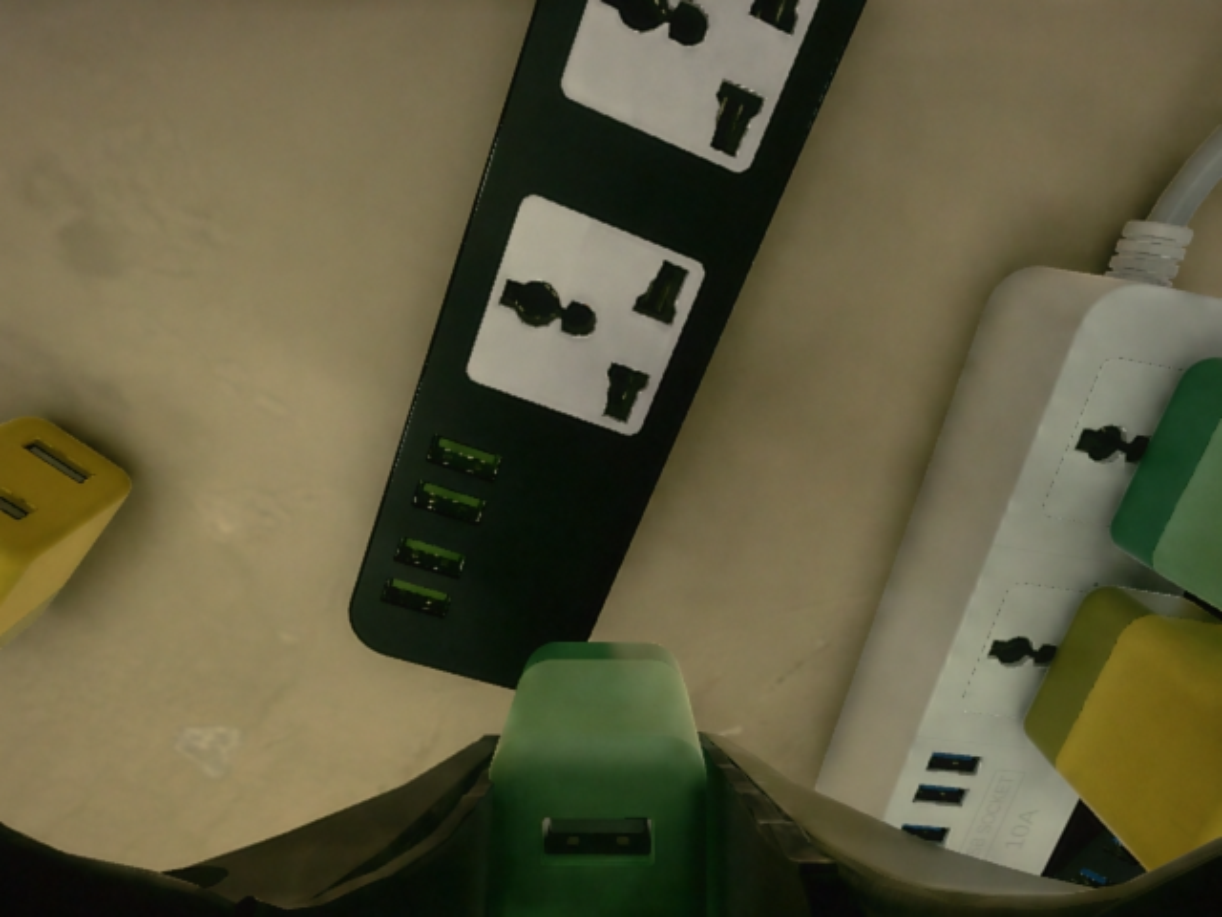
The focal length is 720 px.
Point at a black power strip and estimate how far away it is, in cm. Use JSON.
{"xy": [510, 386], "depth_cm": 13.0}
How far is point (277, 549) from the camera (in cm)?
17.1
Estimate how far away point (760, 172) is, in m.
0.121
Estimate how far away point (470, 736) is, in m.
0.193
